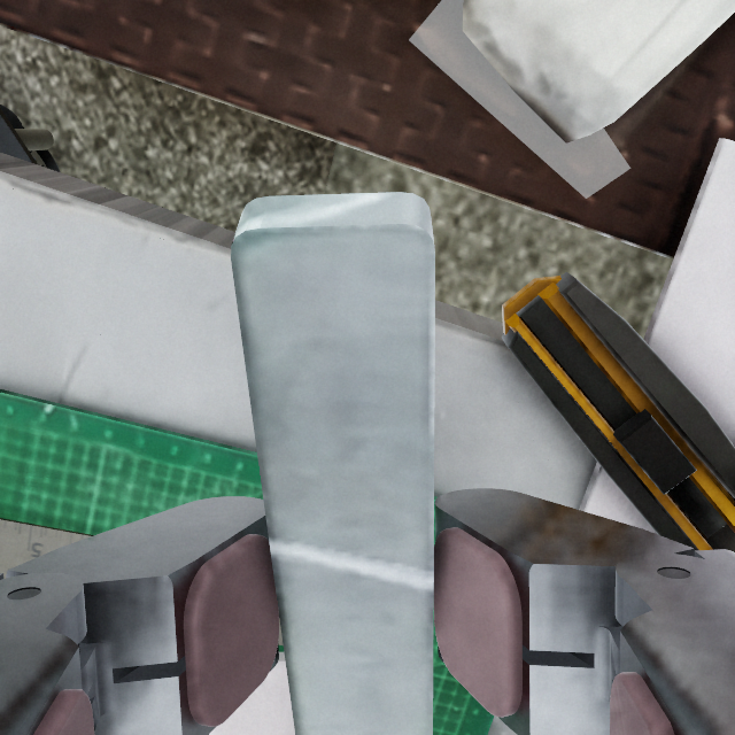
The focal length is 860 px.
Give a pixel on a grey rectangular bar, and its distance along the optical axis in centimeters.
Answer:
[301,269], 13.1 centimeters

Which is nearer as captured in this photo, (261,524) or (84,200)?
(261,524)

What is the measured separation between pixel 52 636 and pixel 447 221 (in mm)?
923

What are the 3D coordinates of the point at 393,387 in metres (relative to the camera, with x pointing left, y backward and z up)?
(-0.004, -0.143, -0.003)

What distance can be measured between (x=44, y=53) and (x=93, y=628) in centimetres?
95.5

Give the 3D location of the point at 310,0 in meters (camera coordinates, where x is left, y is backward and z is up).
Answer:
(0.017, -0.260, 0.111)

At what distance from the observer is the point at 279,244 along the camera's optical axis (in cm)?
12.9

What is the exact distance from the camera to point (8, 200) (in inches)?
9.64

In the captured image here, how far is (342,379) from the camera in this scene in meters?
0.14

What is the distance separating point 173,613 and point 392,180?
89.0 centimetres

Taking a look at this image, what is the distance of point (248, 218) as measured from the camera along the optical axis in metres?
0.13

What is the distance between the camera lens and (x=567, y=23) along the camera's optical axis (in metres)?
0.24

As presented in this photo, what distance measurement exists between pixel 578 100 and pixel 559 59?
0.044ft

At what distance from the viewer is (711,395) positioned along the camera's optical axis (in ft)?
0.84

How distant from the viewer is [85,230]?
247 millimetres

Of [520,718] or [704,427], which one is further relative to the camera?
[704,427]

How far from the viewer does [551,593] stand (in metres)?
0.14

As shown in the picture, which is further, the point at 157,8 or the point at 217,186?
the point at 217,186
